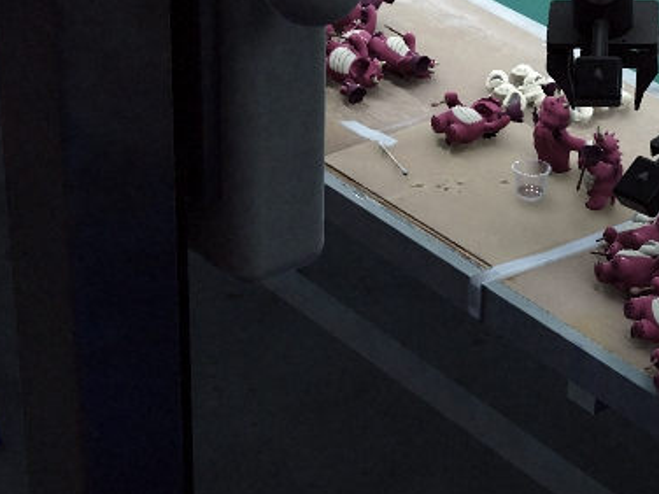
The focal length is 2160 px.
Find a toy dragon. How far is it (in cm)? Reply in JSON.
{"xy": [449, 121], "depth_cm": 221.8}
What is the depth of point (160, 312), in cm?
174.5
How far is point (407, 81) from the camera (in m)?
2.36
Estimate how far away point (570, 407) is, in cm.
317.5
